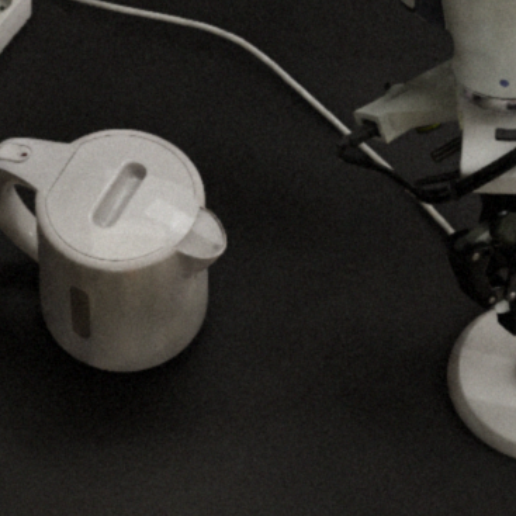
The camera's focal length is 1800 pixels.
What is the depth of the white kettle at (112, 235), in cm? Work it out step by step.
Actual size ≈ 14.3 cm
Endpoints: (39, 274), (203, 189)
Apparent size = sqrt((203 - 39)^2 + (274 - 189)^2) = 185 px
Distance = focal length * actual size / apparent size = 1800 * 14.3 / 185 = 139.1 cm
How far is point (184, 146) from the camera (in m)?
1.518
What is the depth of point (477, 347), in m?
1.404
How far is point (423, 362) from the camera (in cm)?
141.6
